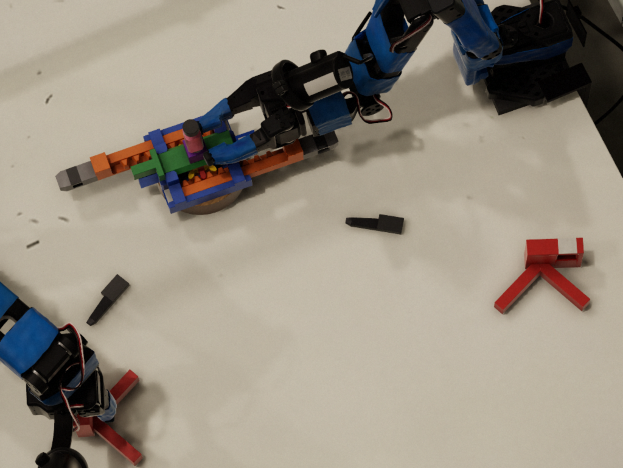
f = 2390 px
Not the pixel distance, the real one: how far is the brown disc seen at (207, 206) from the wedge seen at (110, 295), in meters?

0.13

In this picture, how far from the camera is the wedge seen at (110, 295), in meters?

2.36

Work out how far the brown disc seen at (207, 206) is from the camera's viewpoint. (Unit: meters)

2.37

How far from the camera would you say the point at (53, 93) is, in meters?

2.45

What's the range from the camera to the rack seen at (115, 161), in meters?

2.37

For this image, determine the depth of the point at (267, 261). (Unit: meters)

2.38

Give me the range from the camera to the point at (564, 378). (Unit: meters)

2.33

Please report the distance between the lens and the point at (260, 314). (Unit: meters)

2.36

